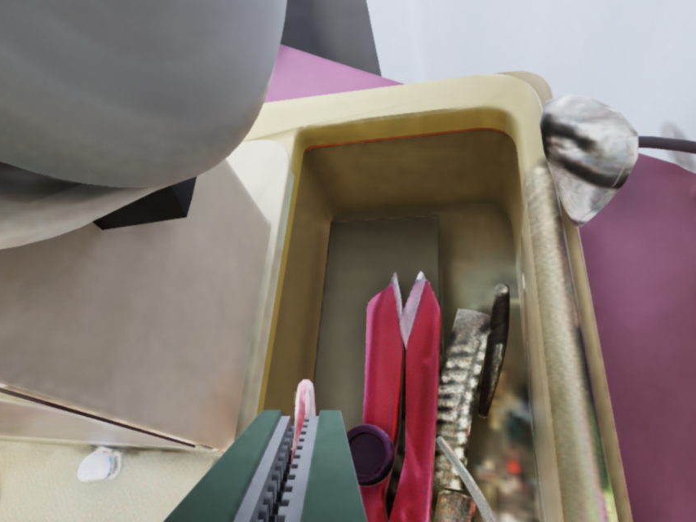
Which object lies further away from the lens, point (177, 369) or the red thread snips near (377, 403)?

the red thread snips near (377, 403)

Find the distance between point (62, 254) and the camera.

about 0.088 m

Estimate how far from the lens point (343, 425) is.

about 0.094 m

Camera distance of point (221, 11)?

about 0.050 m

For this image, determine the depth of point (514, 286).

about 0.226 m

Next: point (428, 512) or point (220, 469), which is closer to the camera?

point (220, 469)

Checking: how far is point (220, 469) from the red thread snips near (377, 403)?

about 0.121 m

